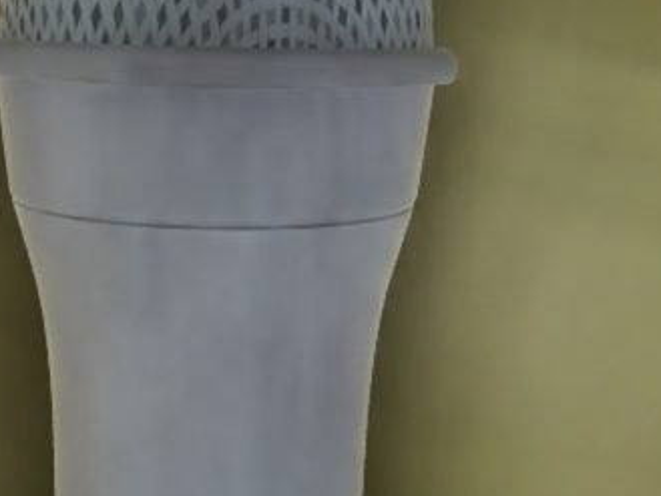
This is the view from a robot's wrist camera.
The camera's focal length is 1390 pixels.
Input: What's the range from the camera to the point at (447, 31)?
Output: 0.17 m
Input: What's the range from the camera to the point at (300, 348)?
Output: 0.14 m
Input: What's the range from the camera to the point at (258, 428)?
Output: 0.14 m
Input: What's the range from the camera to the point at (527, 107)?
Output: 0.18 m
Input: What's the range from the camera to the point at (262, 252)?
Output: 0.13 m
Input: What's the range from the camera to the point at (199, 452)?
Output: 0.14 m
